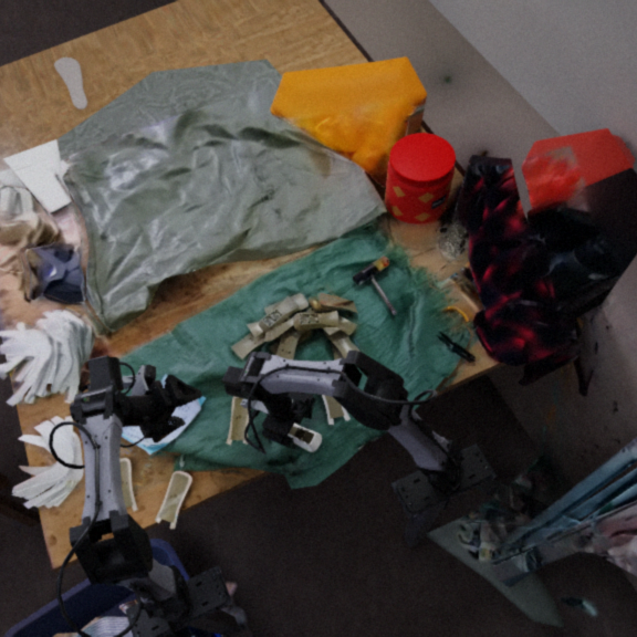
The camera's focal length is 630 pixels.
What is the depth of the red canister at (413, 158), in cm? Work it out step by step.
Real span ≈ 16.3 cm
Opposite edges: (389, 158), (455, 158)
Span in the image = 455 - 389 = 66 px
Distance from the camera = focal length × real span / span in the image = 630 × 16.3 / 66 = 155.6 cm
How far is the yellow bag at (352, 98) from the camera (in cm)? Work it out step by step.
Real span ≈ 27.7 cm
Opposite edges: (324, 153), (371, 61)
Span in the image = √((371 - 324)² + (153 - 61)²) = 103 px
Distance from the camera = focal length × real span / span in the image = 630 × 27.7 / 103 = 169.4 cm
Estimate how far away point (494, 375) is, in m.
2.158
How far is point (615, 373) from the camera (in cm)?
150.4
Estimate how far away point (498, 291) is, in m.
1.504
